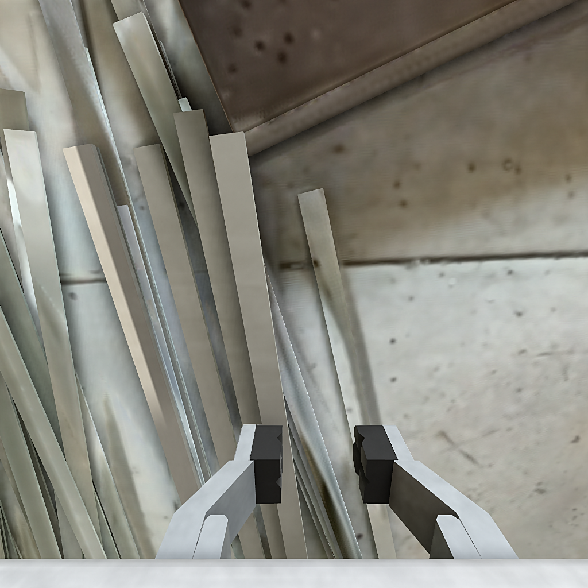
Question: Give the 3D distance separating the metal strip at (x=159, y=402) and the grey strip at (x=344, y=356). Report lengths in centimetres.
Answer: 9.7cm or so.

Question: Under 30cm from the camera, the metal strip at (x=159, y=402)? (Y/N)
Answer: Y

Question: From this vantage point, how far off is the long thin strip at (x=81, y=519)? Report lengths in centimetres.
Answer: Approximately 15.7cm.

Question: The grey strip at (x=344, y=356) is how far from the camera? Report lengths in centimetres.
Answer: Its depth is about 14.3cm.

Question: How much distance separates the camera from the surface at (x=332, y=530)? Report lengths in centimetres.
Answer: The depth is 16.3cm.

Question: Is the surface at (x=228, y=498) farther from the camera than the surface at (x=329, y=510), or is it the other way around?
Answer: The surface at (x=329, y=510) lies farther out.

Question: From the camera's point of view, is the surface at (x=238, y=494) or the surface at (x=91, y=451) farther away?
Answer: That's the surface at (x=91, y=451).

